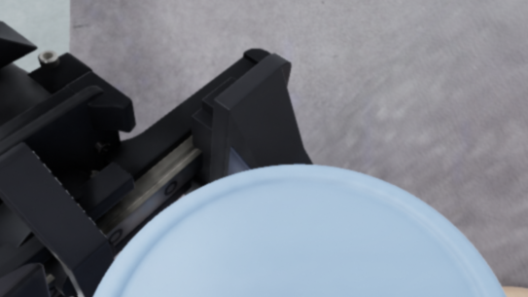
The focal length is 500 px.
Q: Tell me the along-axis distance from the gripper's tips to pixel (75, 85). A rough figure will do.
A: 0.05 m along the approach axis.
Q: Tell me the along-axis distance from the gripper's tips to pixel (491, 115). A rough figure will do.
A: 0.36 m along the approach axis.
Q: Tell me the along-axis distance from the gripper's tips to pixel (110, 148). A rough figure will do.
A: 0.06 m along the approach axis.
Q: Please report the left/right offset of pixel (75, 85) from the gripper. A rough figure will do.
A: Looks like 0.06 m left.
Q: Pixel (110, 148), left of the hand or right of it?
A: It's left for pixel (110, 148).
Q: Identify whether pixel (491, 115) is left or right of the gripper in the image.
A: My answer: right.
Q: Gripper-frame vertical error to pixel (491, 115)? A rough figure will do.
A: Go 0.11 m down.
